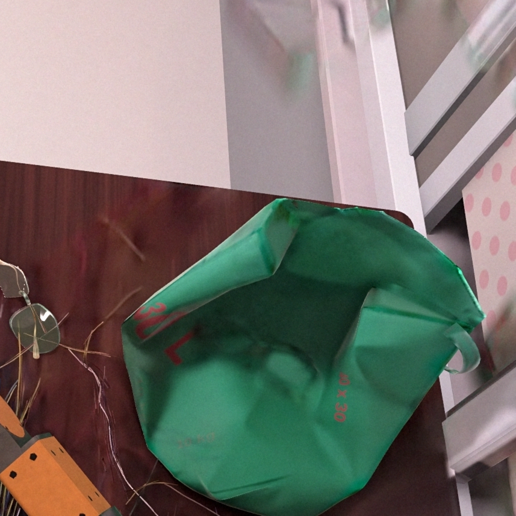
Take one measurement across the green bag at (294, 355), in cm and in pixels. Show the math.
Actual size ≈ 36.7 cm
Edges: (169, 471), (425, 237)
Size in the image = sqrt((425 - 169)^2 + (471 - 237)^2) = 347 px
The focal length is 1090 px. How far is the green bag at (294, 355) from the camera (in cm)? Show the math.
Depth = focal length * actual size / size in the image = 1090 * 36.7 / 347 = 115.3 cm
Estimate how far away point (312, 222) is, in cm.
114.0
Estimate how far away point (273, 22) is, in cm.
216.8
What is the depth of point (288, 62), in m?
2.050
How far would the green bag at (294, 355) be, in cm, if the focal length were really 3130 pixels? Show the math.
Depth = focal length * actual size / size in the image = 3130 * 36.7 / 347 = 331.0 cm
